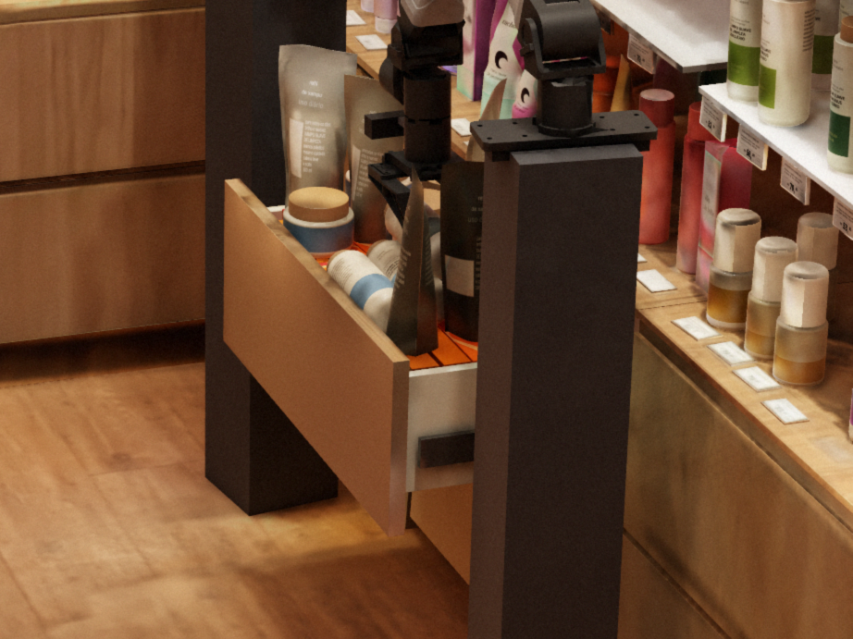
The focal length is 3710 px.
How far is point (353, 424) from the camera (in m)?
4.46
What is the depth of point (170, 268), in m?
5.56
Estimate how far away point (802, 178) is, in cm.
404.7
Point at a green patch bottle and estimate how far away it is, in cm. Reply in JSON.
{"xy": [777, 105], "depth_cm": 412.9}
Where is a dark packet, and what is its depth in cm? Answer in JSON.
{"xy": [418, 309], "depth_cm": 436.9}
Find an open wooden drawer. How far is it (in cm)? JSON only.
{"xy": [324, 343], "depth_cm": 452.1}
